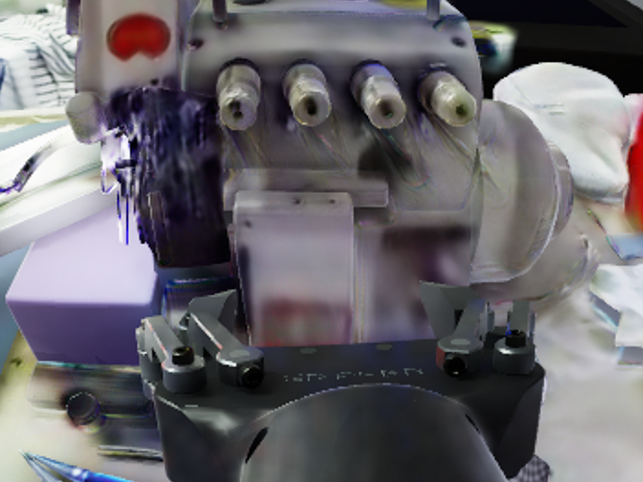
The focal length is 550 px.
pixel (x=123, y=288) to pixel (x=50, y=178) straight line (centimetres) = 13.0
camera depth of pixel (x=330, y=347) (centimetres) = 14.5
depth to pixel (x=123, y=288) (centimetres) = 32.6
